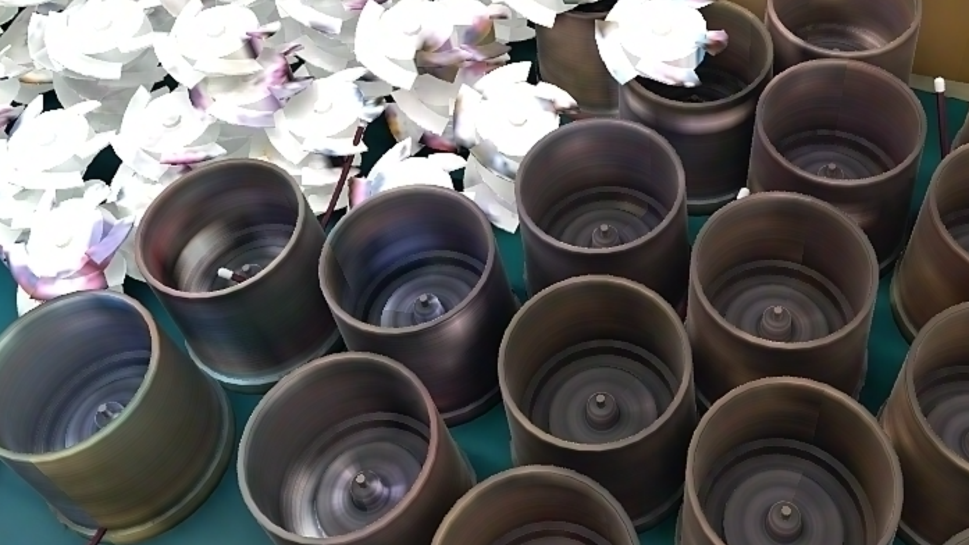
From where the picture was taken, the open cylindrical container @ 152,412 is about 12.3 inches away.
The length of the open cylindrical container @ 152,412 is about 3.3 inches.
